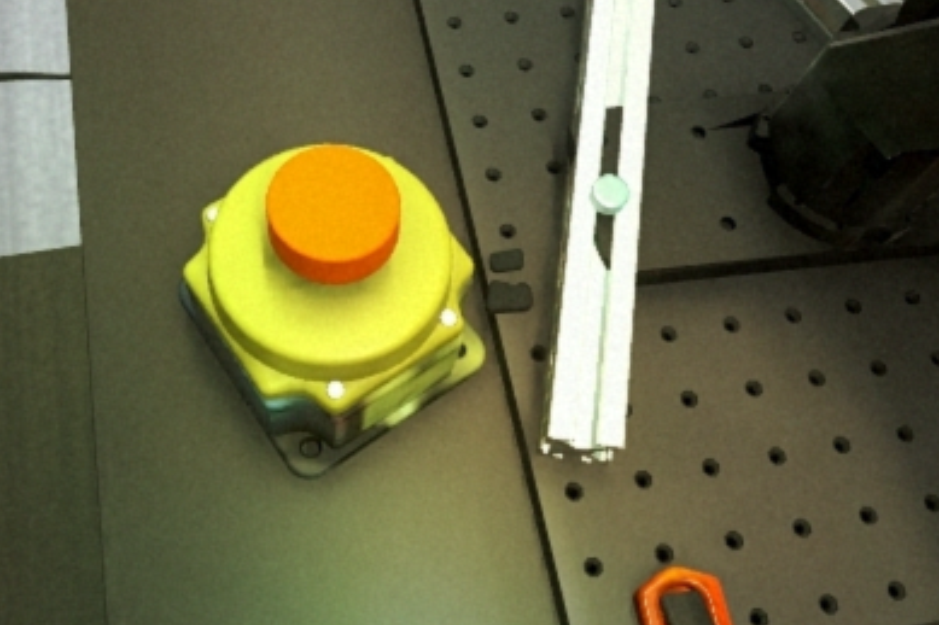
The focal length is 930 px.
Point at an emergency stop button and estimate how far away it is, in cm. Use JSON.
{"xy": [302, 314], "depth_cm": 28.3}
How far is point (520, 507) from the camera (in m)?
0.328
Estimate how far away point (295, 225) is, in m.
0.263
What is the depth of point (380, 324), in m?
0.284
